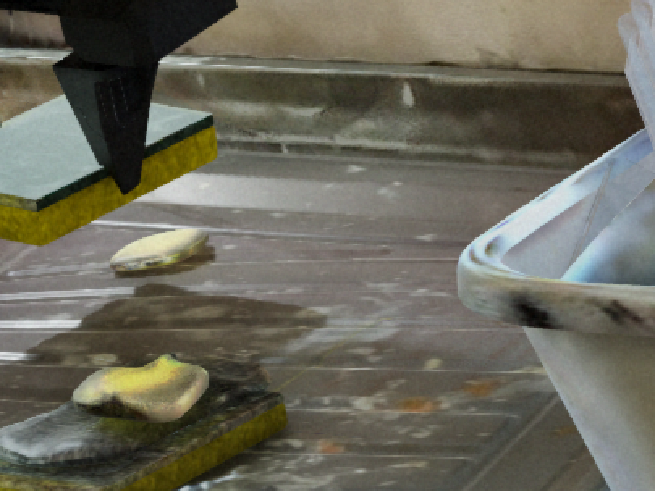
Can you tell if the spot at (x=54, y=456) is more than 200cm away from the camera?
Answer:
No
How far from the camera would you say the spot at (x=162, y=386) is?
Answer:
116.3cm
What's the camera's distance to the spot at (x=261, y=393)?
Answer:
119.9cm
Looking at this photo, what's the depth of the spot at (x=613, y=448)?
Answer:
103.5cm
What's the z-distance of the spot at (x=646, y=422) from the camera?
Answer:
102.1cm
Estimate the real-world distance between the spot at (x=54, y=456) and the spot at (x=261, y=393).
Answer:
9.3cm
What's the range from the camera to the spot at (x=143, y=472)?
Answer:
113.7cm
